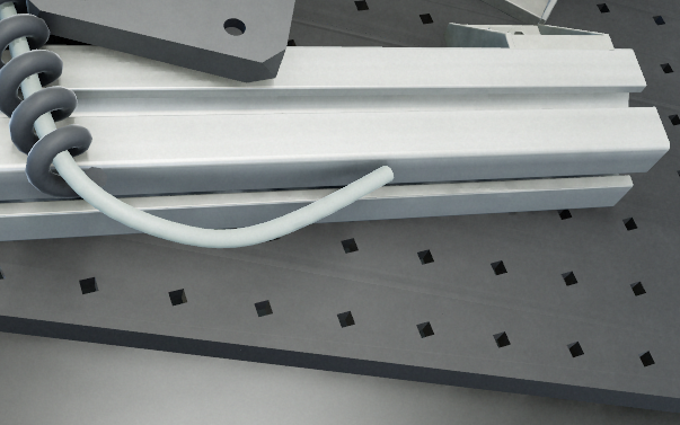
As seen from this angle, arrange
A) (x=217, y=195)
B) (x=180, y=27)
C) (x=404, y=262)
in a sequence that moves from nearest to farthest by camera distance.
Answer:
(x=180, y=27)
(x=217, y=195)
(x=404, y=262)

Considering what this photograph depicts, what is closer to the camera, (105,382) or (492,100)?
(105,382)

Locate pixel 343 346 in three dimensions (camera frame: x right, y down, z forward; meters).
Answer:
(0.001, 0.040, 0.271)

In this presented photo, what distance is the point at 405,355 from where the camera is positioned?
27.4 cm

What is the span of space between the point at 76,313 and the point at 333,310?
2.91 inches

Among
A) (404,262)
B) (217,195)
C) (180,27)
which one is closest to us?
(180,27)

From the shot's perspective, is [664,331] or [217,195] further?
[664,331]

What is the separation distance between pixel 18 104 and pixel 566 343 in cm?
17.7

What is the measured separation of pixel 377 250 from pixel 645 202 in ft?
0.34

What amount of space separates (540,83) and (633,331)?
87 mm

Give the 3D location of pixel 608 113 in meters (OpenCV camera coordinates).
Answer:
(0.085, -0.031, 0.288)

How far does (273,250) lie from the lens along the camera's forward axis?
0.923ft

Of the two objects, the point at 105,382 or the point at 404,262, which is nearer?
the point at 105,382

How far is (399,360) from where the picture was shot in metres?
0.27

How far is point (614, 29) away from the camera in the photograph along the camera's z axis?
14.34 inches

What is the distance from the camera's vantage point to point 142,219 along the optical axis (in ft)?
0.72

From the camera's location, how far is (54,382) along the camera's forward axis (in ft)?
0.85

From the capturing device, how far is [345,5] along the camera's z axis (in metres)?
0.34

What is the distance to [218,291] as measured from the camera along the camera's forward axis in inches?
10.66

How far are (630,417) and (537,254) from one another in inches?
2.41

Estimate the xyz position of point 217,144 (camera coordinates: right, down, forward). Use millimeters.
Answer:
(-33, -18, 248)

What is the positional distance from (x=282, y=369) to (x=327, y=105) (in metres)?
0.08

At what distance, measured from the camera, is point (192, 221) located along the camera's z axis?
0.27 metres
